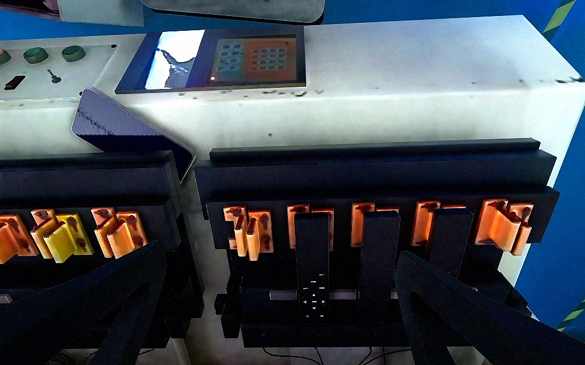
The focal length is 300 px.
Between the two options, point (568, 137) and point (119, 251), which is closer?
point (119, 251)

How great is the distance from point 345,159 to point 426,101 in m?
0.133

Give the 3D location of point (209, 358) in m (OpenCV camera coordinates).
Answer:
(-0.167, 0.356, 0.598)

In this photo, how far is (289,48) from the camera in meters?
0.426

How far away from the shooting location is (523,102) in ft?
1.189

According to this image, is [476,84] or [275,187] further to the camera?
[476,84]

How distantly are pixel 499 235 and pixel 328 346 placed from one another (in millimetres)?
238

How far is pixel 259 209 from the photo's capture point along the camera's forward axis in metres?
0.326

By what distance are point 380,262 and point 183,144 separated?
278 millimetres

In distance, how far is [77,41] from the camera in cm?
47.8

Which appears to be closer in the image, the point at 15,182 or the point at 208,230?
the point at 15,182

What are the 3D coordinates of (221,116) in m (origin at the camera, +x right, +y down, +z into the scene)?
(-0.091, -0.084, 0.379)

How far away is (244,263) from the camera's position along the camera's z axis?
1.253ft

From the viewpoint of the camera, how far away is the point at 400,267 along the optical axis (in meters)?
0.113

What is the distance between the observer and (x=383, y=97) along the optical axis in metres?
0.364

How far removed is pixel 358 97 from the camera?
0.365m

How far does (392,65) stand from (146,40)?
371 millimetres

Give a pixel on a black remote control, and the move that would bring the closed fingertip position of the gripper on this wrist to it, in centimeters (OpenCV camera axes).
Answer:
(307, 243), offset (1.9, 3.3, 18.9)
